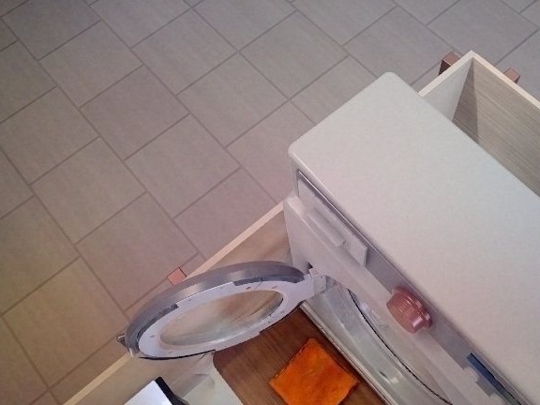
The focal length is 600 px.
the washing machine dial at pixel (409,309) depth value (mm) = 546
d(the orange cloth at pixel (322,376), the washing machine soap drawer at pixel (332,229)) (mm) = 425
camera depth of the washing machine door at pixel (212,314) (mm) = 773
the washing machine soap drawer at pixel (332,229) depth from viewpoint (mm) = 604
